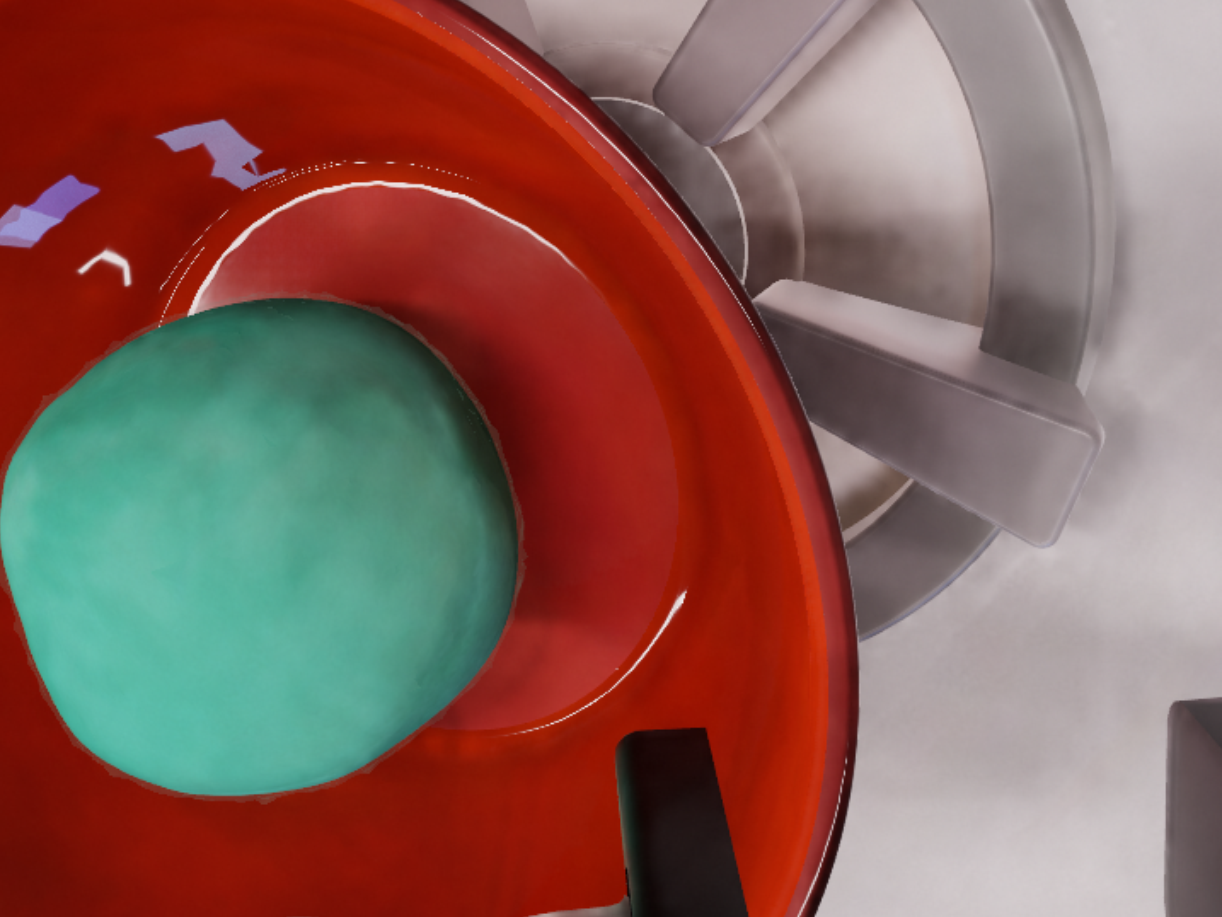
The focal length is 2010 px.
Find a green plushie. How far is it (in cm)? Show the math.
Position in the image: (176, 605)
Endpoints: (22, 643), (502, 451)
Size in the image = √((502 - 22)² + (643 - 451)²) = 517 px
True size ≈ 6.5 cm
Distance from the camera = focal length · true size / size in the image = 2010 · 6.5 / 517 = 25.3 cm
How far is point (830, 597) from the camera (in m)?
0.204
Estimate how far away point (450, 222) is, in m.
0.269
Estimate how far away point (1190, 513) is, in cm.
26.8
